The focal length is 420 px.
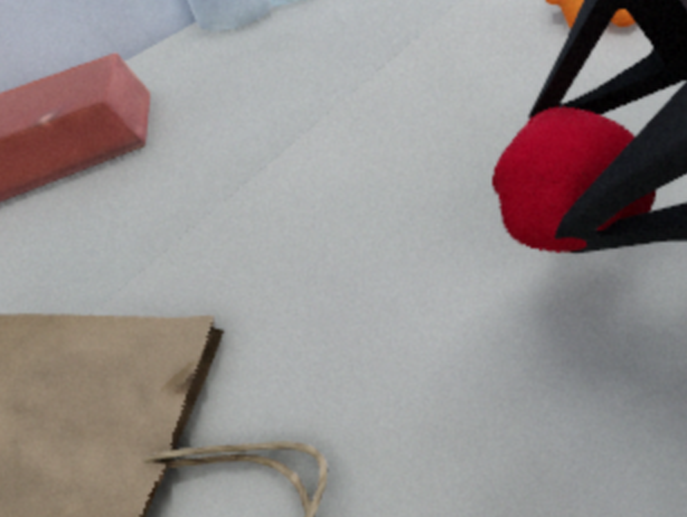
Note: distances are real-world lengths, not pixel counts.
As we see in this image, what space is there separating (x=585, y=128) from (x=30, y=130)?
486 mm

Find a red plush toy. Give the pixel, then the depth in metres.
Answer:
(533,215), 0.133 metres

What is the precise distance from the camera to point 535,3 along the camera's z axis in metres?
0.409

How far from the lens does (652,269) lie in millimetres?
190

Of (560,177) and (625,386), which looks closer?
(560,177)

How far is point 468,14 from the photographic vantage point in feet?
1.466

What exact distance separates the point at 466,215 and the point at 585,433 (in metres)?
0.150

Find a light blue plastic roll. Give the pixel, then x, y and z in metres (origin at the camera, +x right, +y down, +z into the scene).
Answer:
[222, 5], at (-0.134, -0.349, 0.629)

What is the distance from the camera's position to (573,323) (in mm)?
197

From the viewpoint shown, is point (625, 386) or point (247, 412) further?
point (247, 412)

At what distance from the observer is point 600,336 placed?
187 millimetres

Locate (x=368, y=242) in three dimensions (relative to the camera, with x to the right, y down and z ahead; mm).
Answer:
(28, -13, 296)

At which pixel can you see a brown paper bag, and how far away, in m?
[27,502], 0.244 m

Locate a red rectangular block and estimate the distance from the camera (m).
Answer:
[16,139], 0.481 m

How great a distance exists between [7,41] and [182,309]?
48.8cm

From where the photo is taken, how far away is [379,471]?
0.682ft

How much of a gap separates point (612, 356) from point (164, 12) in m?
0.749

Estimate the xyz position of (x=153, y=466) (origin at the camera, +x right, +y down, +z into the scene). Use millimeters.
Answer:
(-72, 93, 249)

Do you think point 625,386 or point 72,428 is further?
point 72,428

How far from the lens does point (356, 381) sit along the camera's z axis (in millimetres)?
240

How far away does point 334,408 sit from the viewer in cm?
23.7
